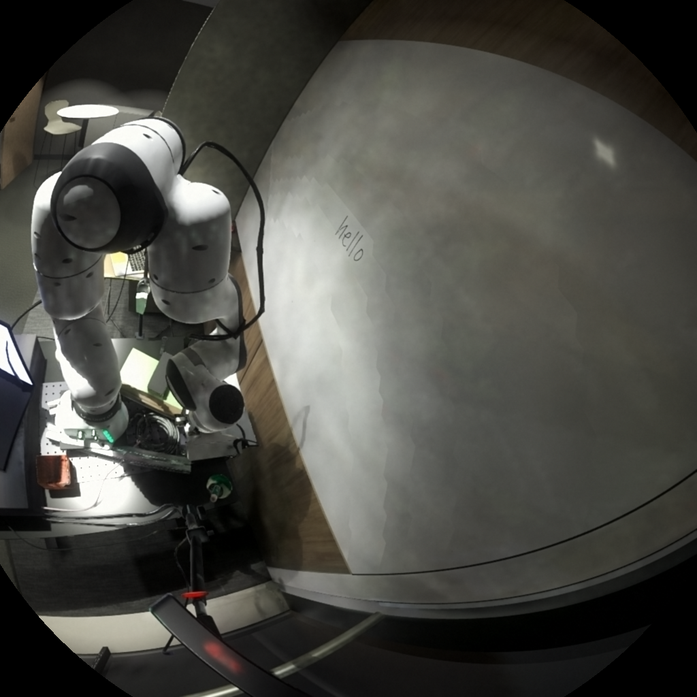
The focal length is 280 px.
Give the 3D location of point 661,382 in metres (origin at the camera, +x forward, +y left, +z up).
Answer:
(0.214, -0.435, -0.047)

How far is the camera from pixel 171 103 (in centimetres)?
77.9

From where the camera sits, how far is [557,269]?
1.125 ft

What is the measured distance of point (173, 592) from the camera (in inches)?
33.56

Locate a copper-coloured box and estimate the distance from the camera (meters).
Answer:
(60, 468), 0.370 meters

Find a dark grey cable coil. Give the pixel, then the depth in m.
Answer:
[165, 446], 0.628 m

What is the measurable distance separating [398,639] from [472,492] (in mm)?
669

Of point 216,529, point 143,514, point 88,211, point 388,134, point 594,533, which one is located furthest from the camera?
point 216,529

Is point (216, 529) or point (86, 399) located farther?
point (216, 529)

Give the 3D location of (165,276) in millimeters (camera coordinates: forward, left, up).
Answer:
(268, 209, 82)

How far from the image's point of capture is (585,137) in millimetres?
259

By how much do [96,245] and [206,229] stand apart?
0.117 meters

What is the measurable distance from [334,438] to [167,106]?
63.67 inches

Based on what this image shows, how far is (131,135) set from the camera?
0.147 m

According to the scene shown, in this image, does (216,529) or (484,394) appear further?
(216,529)

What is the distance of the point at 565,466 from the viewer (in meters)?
0.323

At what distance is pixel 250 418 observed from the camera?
123.4 centimetres

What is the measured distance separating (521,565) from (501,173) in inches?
28.47

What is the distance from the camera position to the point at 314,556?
846 mm
